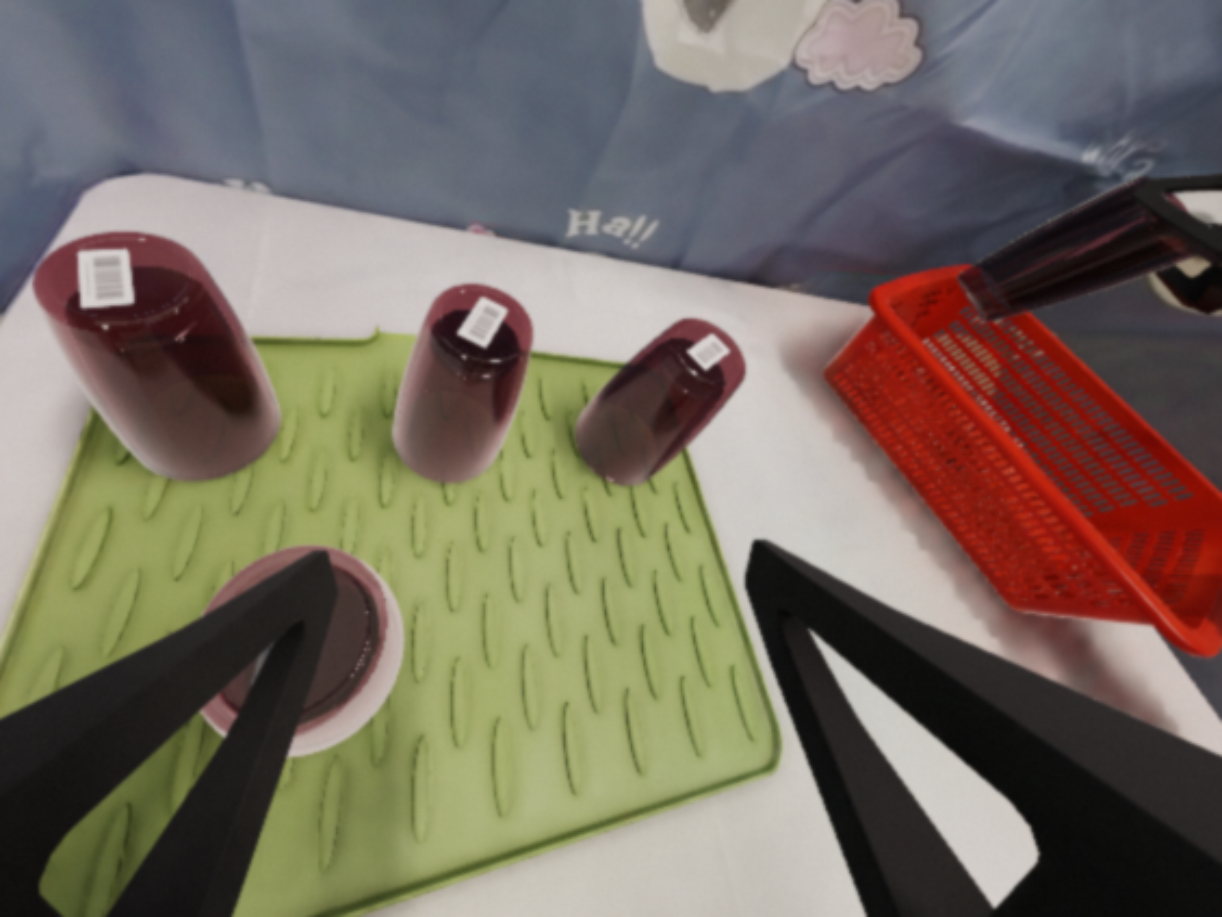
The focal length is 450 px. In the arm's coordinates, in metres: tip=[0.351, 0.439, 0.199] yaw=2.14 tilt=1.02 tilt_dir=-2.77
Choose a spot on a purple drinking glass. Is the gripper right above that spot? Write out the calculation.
Purple drinking glass: at (191, 369)
Where the gripper would land: (439, 639)
Gap right in the image ~ -0.130 m
Gap up in the image ~ 0.096 m
Image right, in the arm's axes = (cos(yaw), sin(yaw)) = (cos(2.14), sin(2.14)) = (-0.539, 0.842)
Image up, in the arm's axes = (-sin(yaw), cos(yaw)) = (-0.842, -0.539)
Move = gap right * image right + gap up * image up = -0.130 * (-0.539, 0.842) + 0.096 * (-0.842, -0.539) = (-0.011, -0.161) m
Goal = tip + move = (0.351, 0.439) + (-0.011, -0.161) = (0.340, 0.278) m
Length of the move = sqrt((-0.011)**2 + (-0.161)**2) = 0.161 m
Lined up (within 0.02 m)? 0.161 >= 0.02, so no
